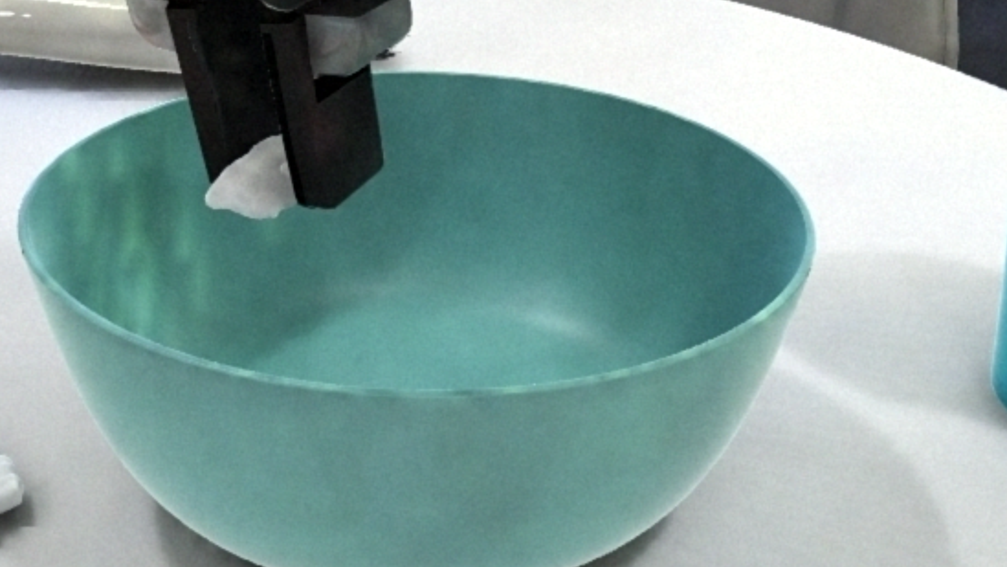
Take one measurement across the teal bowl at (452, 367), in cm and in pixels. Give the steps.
Actual size ≈ 13.6 cm
Opposite edges: (51, 332), (786, 332)
Size in the image = 786 - 51 = 735 px
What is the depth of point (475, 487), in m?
0.239
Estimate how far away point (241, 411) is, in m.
0.232
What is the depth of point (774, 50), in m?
0.651
